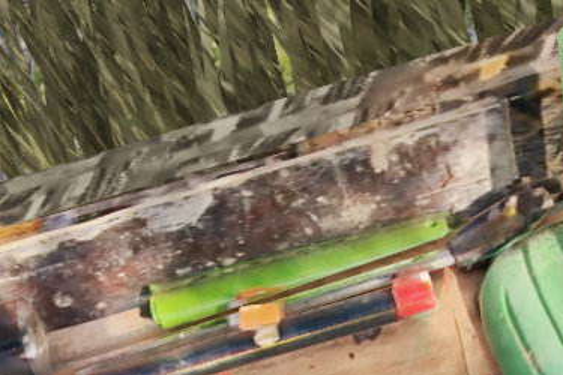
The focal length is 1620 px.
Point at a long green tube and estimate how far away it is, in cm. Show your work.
Position in the image: (216, 290)
Opposite edges: (141, 317), (441, 217)
Size in pixels = √((441 − 141)² + (317 − 217)²) = 316 px
Physical size ≈ 39.5 cm
Depth = focal length × physical size / size in pixels = 1620 × 39.5 / 316 = 202.5 cm
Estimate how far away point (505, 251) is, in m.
1.929
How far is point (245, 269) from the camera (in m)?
2.020
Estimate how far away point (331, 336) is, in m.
1.942
